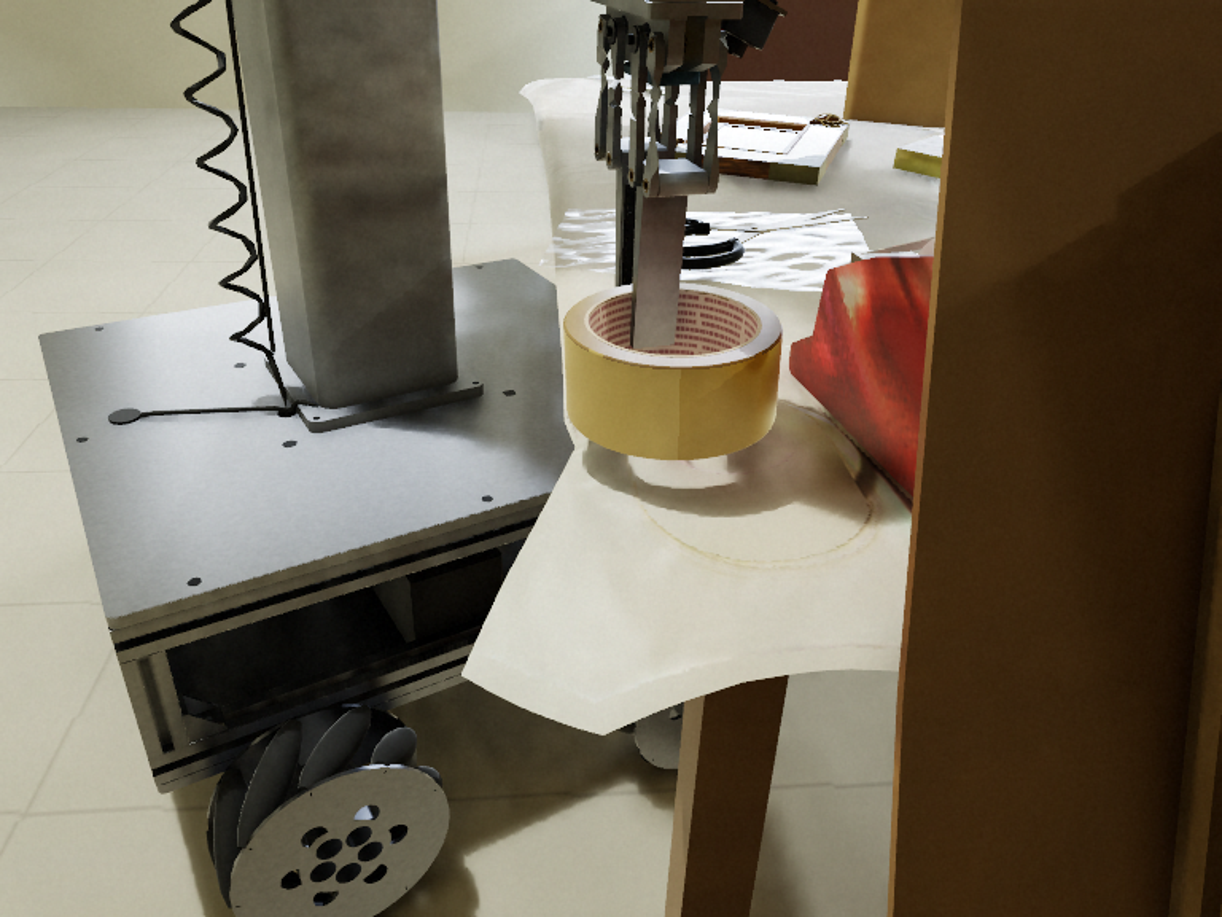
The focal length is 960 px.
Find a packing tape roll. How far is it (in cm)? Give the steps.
Location: (689, 401)
Edges: (565, 371), (779, 371)
Size in the image = 779 - 565 = 214 px
Physical size ≈ 9.4 cm
Depth = focal length * physical size / size in the image = 960 * 9.4 / 214 = 42.2 cm
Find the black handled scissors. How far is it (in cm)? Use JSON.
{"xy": [696, 228], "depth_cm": 73.0}
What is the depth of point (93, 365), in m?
0.994
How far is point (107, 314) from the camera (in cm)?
190.0
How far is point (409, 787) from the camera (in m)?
0.754
